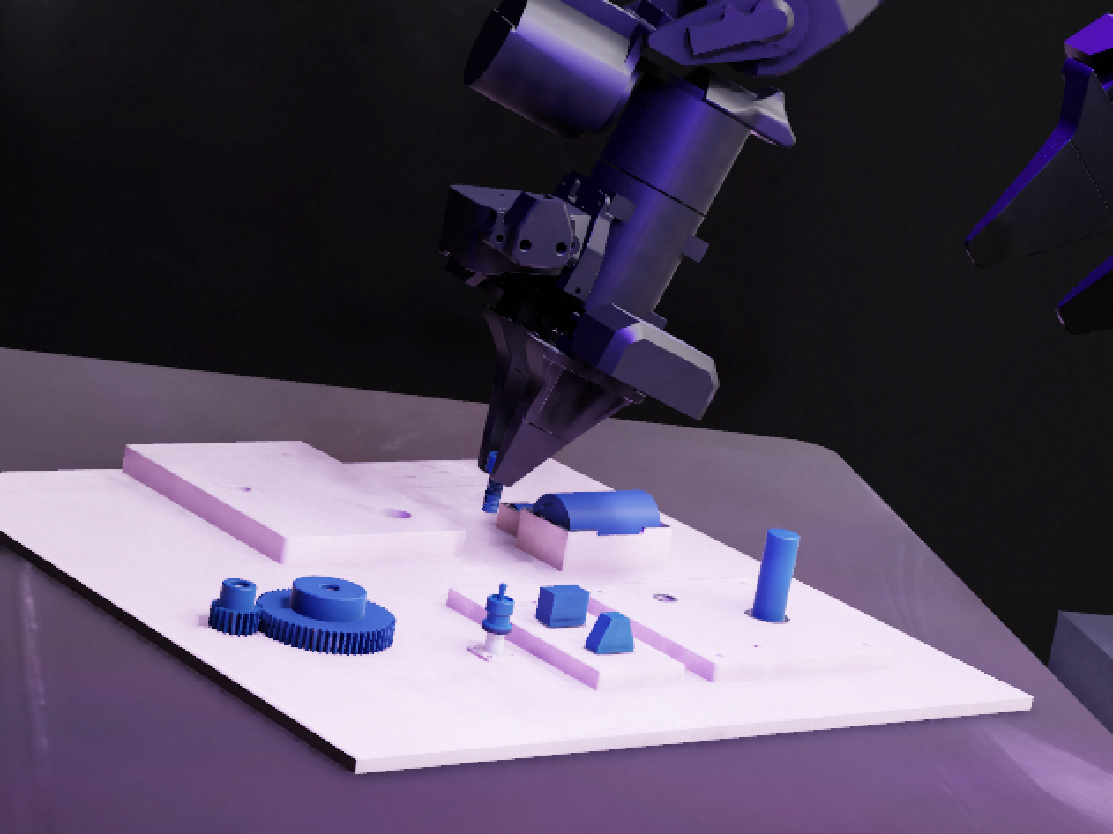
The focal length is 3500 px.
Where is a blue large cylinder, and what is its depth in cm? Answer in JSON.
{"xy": [598, 506], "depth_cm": 172.1}
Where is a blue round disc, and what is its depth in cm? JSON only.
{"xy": [284, 618], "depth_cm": 152.4}
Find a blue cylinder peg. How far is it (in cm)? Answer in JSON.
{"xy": [778, 572], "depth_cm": 164.9}
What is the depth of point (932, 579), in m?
1.840
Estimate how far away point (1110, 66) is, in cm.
121.2
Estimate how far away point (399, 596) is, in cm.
162.0
